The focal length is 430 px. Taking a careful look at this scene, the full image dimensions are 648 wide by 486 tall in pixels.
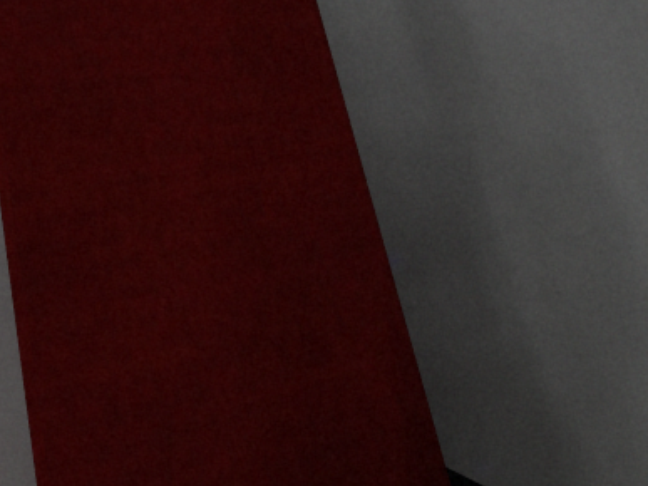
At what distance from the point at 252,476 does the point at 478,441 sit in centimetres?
11.9

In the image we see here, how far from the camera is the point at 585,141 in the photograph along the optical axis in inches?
8.66

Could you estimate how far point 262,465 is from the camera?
2.90 inches

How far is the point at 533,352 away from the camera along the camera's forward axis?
185mm

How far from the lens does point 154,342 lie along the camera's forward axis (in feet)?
0.23

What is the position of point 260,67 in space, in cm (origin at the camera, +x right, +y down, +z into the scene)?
(-1.4, -3.7, 8.9)

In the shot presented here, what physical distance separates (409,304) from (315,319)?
0.09 meters

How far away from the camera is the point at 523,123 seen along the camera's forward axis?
0.21m

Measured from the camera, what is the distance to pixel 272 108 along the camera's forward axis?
3.47 inches

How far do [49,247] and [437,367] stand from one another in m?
0.14

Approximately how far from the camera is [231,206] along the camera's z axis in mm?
81

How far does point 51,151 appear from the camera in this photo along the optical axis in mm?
70

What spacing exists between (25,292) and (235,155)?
0.04 m

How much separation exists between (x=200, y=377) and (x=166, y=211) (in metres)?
0.03

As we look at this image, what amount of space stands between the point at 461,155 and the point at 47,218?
0.540 feet

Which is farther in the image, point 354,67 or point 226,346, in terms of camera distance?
point 354,67

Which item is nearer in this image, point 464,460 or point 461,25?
point 464,460

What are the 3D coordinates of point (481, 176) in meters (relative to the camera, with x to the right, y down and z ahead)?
(0.062, -0.027, 0.194)

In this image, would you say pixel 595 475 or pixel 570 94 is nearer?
pixel 595 475

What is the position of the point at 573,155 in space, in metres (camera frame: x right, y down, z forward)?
(0.107, -0.039, 0.215)

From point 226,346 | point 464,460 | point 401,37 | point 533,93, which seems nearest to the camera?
point 226,346

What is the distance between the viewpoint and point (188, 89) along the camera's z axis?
0.269 feet

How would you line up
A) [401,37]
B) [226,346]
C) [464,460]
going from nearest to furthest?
1. [226,346]
2. [464,460]
3. [401,37]
